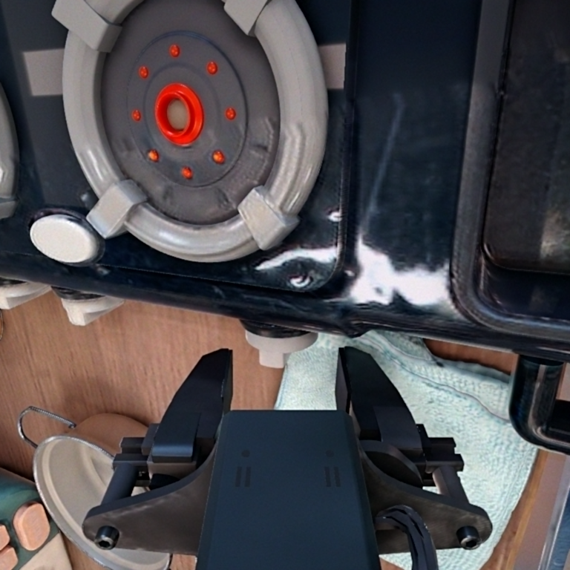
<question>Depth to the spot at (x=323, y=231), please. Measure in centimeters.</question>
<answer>11.7 cm</answer>
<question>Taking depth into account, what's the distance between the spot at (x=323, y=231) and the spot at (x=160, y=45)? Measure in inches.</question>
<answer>2.5 in</answer>
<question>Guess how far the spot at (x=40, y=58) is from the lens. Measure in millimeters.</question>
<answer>135 mm</answer>
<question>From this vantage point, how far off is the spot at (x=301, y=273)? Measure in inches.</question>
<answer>4.9 in</answer>
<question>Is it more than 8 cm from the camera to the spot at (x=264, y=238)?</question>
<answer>Yes</answer>
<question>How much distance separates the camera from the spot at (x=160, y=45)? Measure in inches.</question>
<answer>4.5 in</answer>
